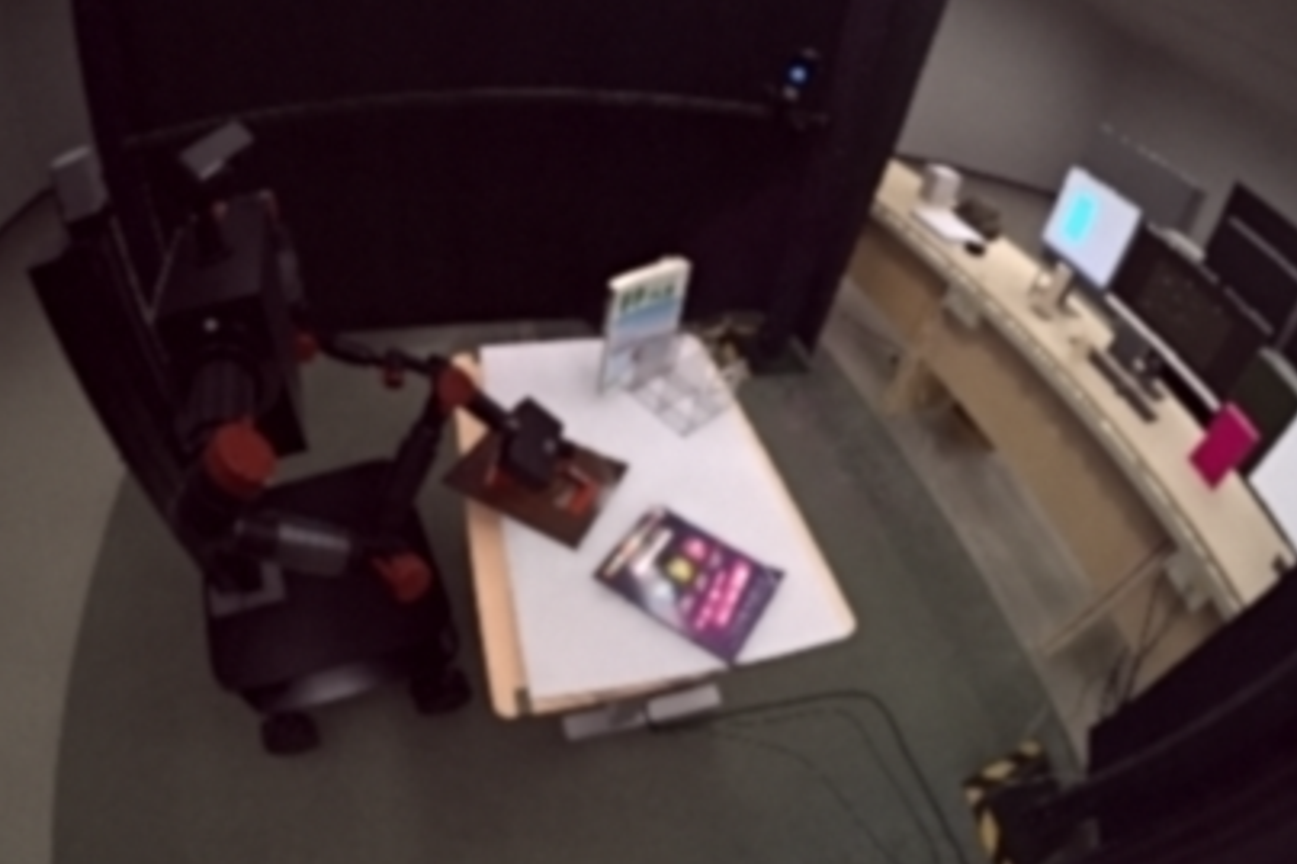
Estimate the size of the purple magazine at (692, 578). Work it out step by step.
Actual span ≈ 25.7 cm
Edge pixels: (622, 536), (760, 619)
Span in pixels = √((760 - 622)² + (619 - 536)²) = 161 px
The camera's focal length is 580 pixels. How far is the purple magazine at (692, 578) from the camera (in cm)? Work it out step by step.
Distance = focal length · actual span / span in pixels = 580 · 25.7 / 161 = 92.6 cm
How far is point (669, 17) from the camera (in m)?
1.545
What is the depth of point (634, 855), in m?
1.060
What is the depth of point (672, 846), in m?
1.082
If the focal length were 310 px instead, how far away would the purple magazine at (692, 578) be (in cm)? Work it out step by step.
Distance = focal length · actual span / span in pixels = 310 · 25.7 / 161 = 49.5 cm
